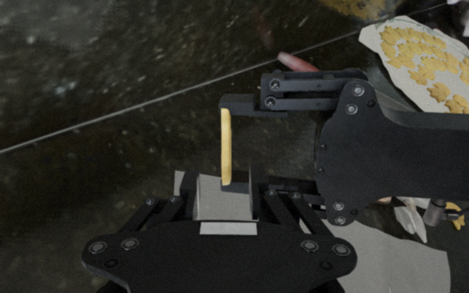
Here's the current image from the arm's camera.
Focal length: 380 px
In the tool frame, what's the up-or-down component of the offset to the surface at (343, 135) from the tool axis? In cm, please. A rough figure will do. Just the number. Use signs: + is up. +2
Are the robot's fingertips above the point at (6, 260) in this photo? yep
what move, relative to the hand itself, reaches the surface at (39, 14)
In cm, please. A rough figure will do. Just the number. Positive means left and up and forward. (+14, +7, +12)
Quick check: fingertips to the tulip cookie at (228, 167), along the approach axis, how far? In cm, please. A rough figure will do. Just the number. 2
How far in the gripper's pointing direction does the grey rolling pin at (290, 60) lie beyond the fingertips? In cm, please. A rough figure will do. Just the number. 43
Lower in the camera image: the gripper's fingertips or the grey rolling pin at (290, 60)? the gripper's fingertips
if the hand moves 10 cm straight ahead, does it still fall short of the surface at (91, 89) yep
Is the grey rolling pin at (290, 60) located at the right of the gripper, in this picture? yep
